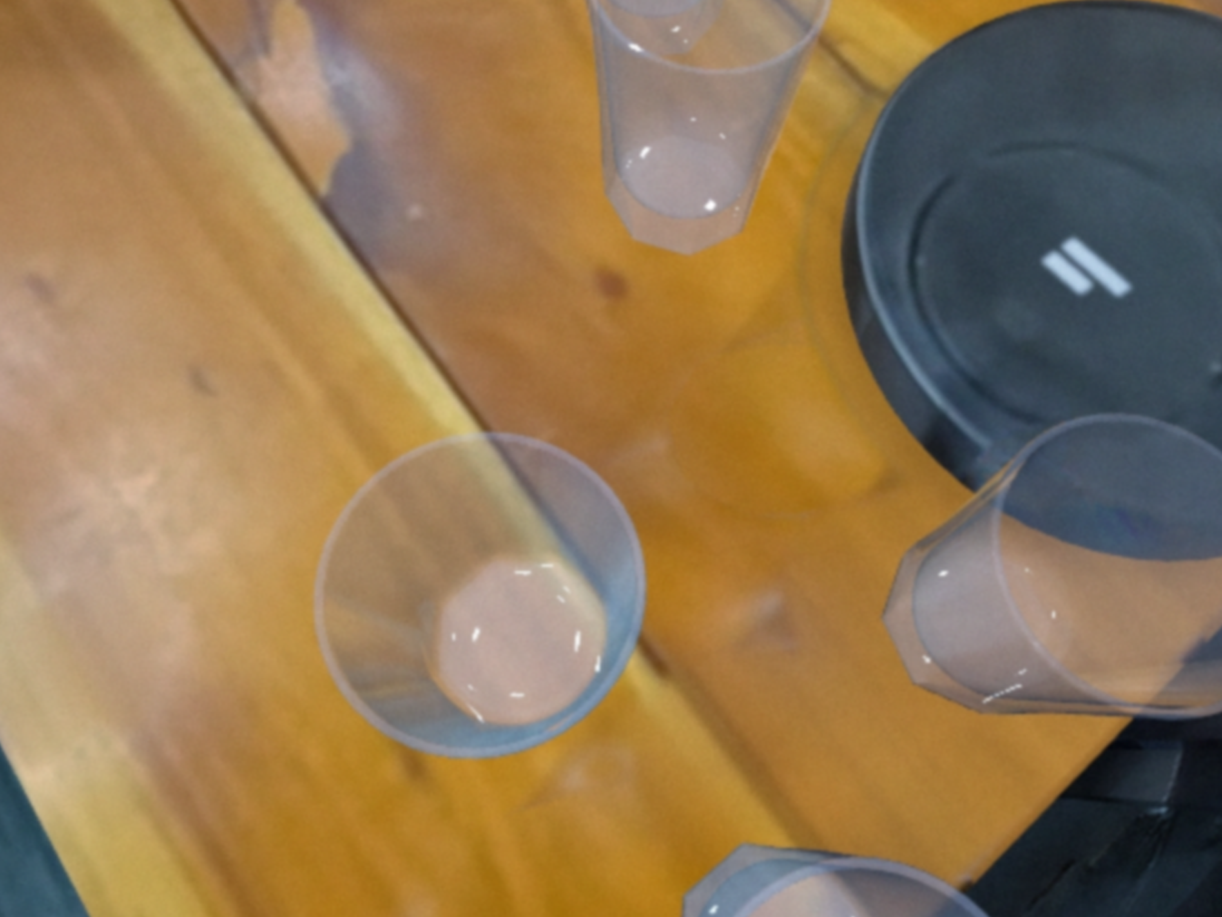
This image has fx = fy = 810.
Is the breadth of the small clear glass at pixel (444,659) smaller than 2 centimetres? Return a boolean. False
Camera distance of the small clear glass at pixel (444,659)? Answer in centimetres. Roughly is fine. Approx. 18 centimetres
